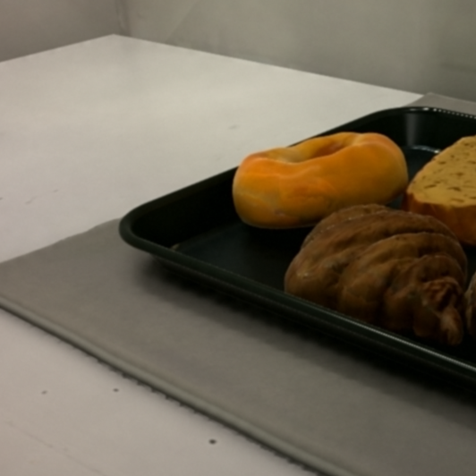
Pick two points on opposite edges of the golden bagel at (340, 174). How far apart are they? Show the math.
Physical span: about 9.0 cm
Edge pixels: (233, 202), (404, 159)
Apparent span = sqrt((404 - 233)^2 + (202 - 159)^2) = 176 px
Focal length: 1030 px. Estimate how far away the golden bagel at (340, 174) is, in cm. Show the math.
Distance = focal length * physical span / apparent span = 1030 * 9.0 / 176 = 52.7 cm
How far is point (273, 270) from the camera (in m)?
0.492
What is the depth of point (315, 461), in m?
0.362
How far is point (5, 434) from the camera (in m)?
0.394
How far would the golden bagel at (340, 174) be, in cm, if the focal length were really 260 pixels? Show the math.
Distance = focal length * physical span / apparent span = 260 * 9.0 / 176 = 13.3 cm
